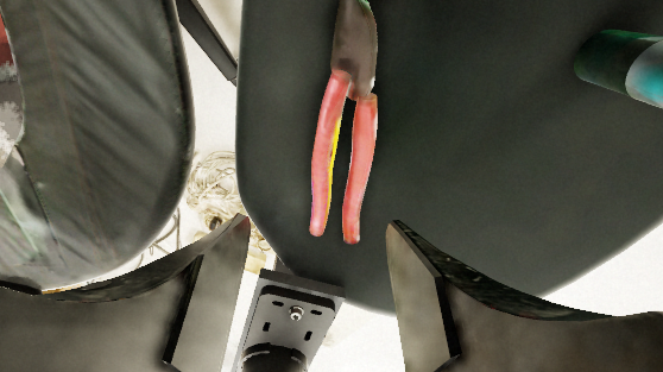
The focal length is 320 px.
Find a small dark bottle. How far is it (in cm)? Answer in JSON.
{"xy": [654, 58], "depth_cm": 15.2}
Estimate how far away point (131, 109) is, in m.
0.184
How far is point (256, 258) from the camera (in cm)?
78.2
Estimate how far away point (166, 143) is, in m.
0.195
